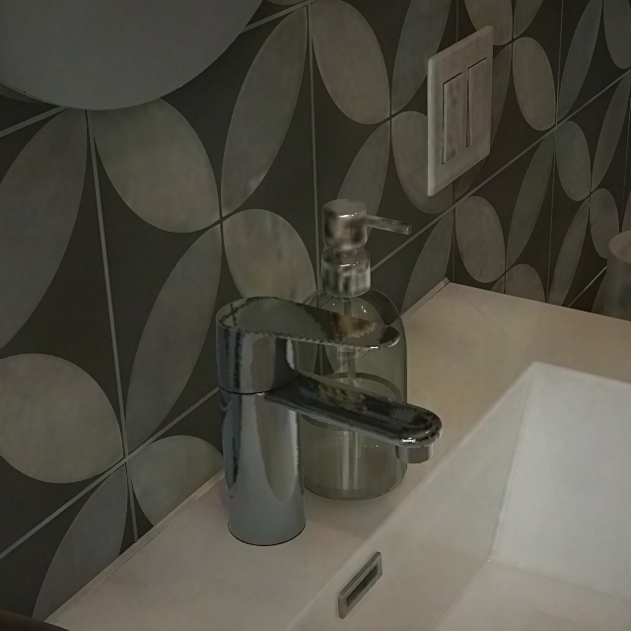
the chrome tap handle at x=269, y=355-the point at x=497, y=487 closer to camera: The chrome tap handle at x=269, y=355
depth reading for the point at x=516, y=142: 48.7 inches
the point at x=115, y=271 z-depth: 29.9 inches
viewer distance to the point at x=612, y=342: 41.5 inches
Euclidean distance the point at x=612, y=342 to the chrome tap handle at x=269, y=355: 15.0 inches
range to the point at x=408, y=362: 40.8 inches
